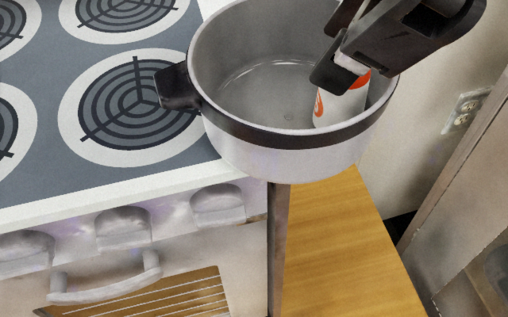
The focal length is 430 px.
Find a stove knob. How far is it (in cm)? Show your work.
Location: (213, 208)
Opposite edges: (190, 210), (244, 201)
Size in the image = √((244 − 190)² + (210 − 201)²) = 55 px
Actual size ≈ 4.1 cm
Depth = focal length × actual size / size in the image = 430 × 4.1 / 55 = 32.1 cm
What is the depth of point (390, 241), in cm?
81.5
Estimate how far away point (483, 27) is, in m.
0.670
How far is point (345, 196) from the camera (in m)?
0.873
